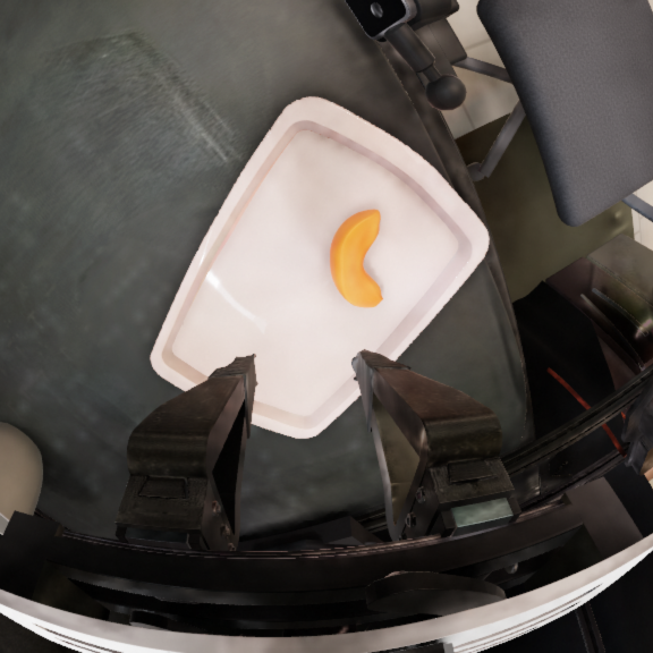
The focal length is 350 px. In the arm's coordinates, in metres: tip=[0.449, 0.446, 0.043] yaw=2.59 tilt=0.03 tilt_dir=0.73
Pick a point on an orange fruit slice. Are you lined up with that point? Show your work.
Orange fruit slice: pixel (345, 254)
Where the gripper would land: (302, 280)
Offset right in the picture ≈ 0.023 m
Offset up in the picture ≈ 0.025 m
Picture right, in the arm's axes = (cos(yaw), sin(yaw)) = (cos(2.59), sin(2.59)) = (-0.852, 0.524)
Picture up, in the arm's axes = (-sin(yaw), cos(yaw)) = (-0.524, -0.852)
Move = offset right × picture right + offset up × picture up = 0.023 × (-0.852, 0.524) + 0.025 × (-0.524, -0.852) = (-0.033, -0.009) m
Target = tip + move = (0.449, 0.446) + (-0.033, -0.009) = (0.416, 0.437) m
Length of the move = √((-0.033)² + (-0.009)²) = 0.034 m
Lined up (within 0.02 m)? 0.034 ≥ 0.02, so no
